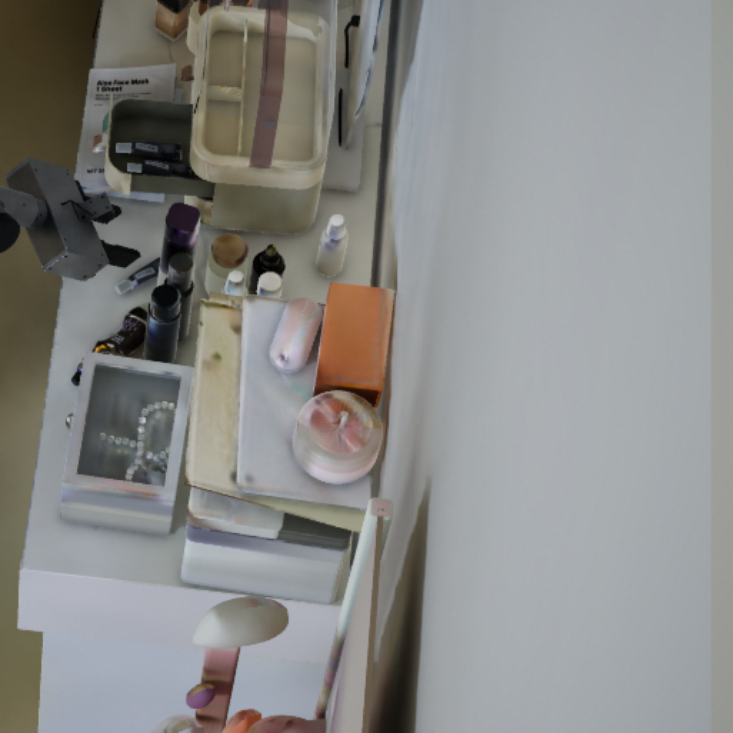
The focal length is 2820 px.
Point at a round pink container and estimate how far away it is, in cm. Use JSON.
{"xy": [347, 465], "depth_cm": 327.4}
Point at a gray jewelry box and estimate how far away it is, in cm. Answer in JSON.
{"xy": [153, 412], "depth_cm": 347.9}
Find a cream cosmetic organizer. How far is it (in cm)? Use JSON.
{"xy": [287, 95], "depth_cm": 350.0}
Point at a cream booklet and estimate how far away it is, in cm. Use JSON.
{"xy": [220, 463], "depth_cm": 332.2}
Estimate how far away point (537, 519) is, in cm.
193.1
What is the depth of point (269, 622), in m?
3.042
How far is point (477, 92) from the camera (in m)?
2.710
